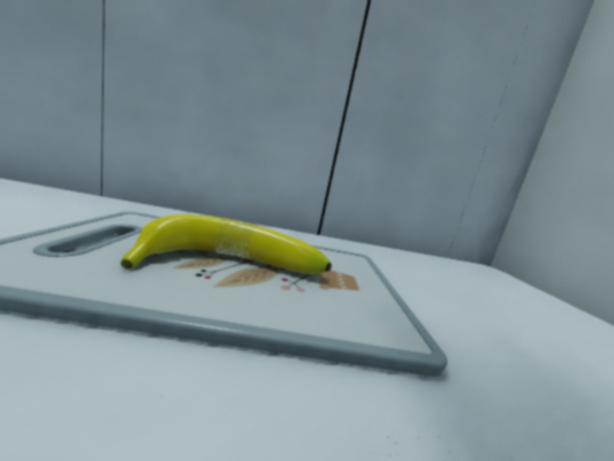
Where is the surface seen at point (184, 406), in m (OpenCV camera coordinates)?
(-0.057, 0.083, 0.118)

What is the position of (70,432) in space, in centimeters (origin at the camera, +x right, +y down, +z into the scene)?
(-9.3, 8.0, 10.0)

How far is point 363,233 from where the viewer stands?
531mm

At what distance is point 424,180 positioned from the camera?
511 mm

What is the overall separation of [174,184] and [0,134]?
0.987 feet

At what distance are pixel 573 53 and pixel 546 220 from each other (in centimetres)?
32.6

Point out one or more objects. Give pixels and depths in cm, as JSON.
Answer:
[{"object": "yellow banana", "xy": [186, 234], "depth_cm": 24.6}, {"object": "white cutting board", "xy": [275, 309], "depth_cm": 19.3}]

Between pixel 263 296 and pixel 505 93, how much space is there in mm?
599

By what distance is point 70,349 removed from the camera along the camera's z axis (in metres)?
0.136

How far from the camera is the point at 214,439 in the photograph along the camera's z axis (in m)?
0.107

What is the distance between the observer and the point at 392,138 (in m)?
0.487

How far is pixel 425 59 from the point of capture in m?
0.456

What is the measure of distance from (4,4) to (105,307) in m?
0.599

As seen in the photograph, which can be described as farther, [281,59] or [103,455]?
[281,59]

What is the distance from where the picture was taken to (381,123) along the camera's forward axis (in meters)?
0.480

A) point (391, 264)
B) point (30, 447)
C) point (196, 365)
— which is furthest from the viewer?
point (391, 264)

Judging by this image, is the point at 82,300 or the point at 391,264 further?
the point at 391,264

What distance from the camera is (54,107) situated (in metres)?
0.443
